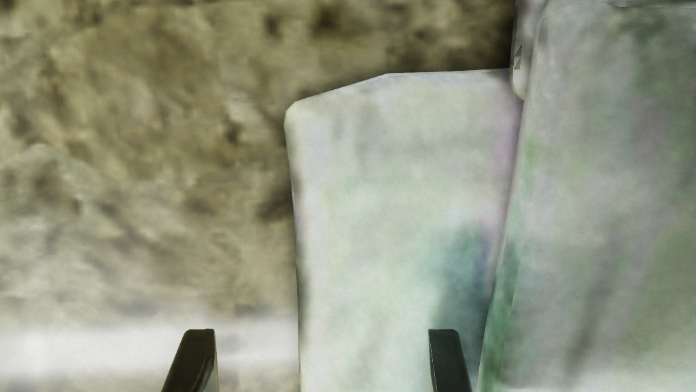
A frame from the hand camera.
distance camera to the surface at (243, 21): 155 millimetres
the surface at (364, 84) distance from lens: 154 millimetres
the surface at (4, 295) z-depth: 174 millimetres
